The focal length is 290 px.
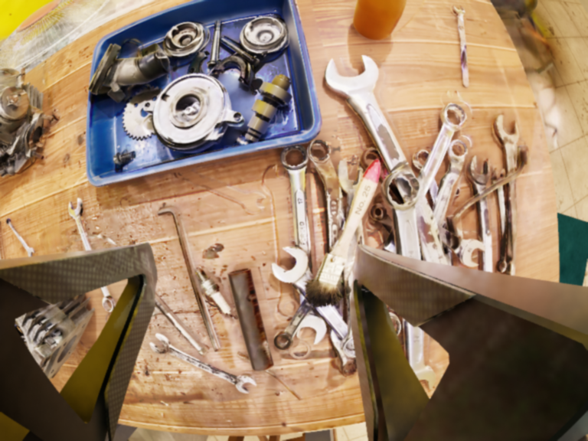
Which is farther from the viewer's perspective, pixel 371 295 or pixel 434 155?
pixel 434 155

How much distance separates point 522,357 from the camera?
19 mm

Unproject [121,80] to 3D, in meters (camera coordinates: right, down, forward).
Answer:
(-0.212, -0.172, 0.279)

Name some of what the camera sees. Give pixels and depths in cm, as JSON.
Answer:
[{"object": "worn wrench", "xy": [336, 197], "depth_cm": 28.9}, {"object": "metal shaft", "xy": [266, 109], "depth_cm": 27.7}, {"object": "round metal component", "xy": [264, 41], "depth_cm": 29.8}, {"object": "round metal cover", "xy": [191, 101], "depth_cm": 28.4}, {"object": "hex key", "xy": [203, 311], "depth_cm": 30.5}, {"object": "large combination wrench", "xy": [403, 239], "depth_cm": 27.2}]

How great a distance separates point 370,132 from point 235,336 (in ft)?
0.890

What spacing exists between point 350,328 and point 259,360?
10.3cm

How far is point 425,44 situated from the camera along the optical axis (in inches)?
11.70

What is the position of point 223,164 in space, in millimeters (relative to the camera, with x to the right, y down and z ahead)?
(-77, -61, 307)

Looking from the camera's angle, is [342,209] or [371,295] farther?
[342,209]

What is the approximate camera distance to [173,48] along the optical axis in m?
0.296

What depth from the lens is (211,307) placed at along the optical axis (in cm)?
30.9

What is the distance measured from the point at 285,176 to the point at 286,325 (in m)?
0.165

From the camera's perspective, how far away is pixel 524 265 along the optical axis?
298 mm

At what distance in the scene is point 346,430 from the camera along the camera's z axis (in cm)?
103.5

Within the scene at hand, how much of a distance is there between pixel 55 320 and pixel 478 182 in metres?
0.515

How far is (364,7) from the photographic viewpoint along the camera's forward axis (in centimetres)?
24.6

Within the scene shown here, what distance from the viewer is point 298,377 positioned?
0.306 meters

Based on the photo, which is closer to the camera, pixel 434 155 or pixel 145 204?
pixel 434 155
